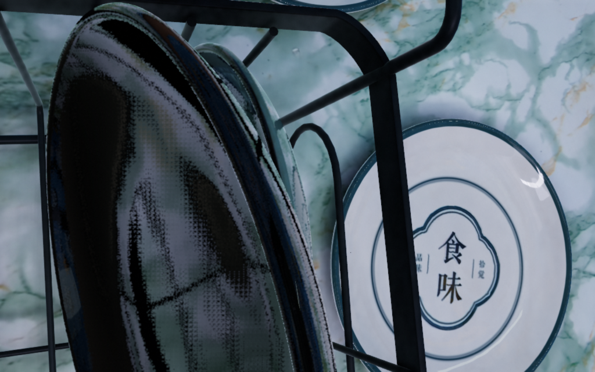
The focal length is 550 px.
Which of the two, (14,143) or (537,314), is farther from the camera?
(537,314)

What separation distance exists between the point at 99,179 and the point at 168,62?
0.077 metres

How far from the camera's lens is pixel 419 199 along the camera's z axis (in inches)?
13.92

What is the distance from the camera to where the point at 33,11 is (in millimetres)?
153

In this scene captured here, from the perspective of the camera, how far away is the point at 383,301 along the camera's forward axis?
13.34 inches

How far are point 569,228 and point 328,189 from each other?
0.194 meters

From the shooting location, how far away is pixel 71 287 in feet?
0.639

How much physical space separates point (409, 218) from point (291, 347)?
0.106m

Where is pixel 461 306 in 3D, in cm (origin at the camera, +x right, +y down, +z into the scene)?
(10.7, 7.8, 35.9)

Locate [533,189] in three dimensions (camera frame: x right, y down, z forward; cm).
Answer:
(16.1, 0.2, 37.7)

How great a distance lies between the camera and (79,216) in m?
0.188

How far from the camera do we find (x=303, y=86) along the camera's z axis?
0.337 m

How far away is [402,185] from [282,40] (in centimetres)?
18.6

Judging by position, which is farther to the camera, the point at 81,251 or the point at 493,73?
the point at 493,73

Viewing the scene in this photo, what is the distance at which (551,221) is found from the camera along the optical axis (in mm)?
379

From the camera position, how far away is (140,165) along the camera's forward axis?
0.157 m

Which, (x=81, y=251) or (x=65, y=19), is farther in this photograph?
(x=65, y=19)

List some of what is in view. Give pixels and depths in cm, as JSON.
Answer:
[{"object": "black wire dish rack", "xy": [282, 16], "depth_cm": 16.8}, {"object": "black plate", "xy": [193, 179], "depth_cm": 13.1}]
